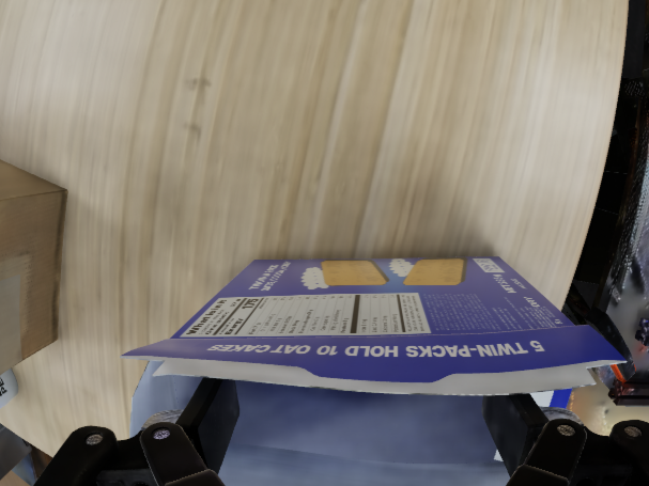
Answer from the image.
**how much farther is point (126, 380) compared to point (252, 216)
A. 5 centimeters B. 25 centimeters C. 12 centimeters D. 54 centimeters**
A. 5 centimeters

**Estimate, in the real 3D scene, the distance from point (252, 216) to point (26, 201).
A. 70 centimeters B. 19 centimeters C. 136 centimeters D. 36 centimeters**
B. 19 centimeters

**Give me the depth of point (165, 51).
A. 17 centimeters B. 12 centimeters C. 8 centimeters D. 26 centimeters**
D. 26 centimeters

**How far away does point (26, 201) sit from the point where this was shot?
A. 47 centimeters B. 25 centimeters C. 87 centimeters D. 14 centimeters**
B. 25 centimeters

